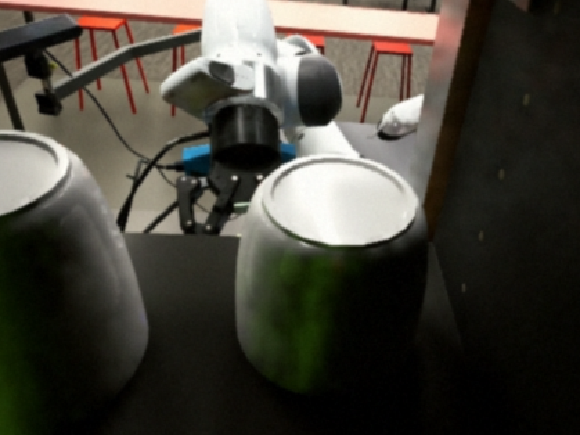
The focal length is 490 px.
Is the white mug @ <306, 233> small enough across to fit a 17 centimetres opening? Yes.
